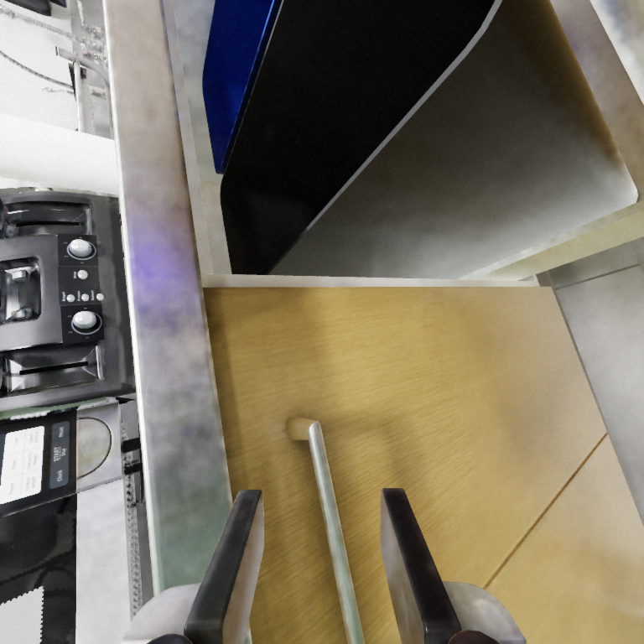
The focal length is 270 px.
left/right distance from the fingertips to the spot at pixel <519, 578>
Reply in plain English.
Maybe 20.8 centimeters right.
how do i move the hand so it points straight at the spot at pixel <104, 596>, left/right and up/down
Reply in plain English.
Just 20.4 centimeters left and 21.3 centimeters down.
How far should the hand move laterally to line up with the spot at pixel <505, 3>? Reply in plain English.
That's 8.1 centimeters right.
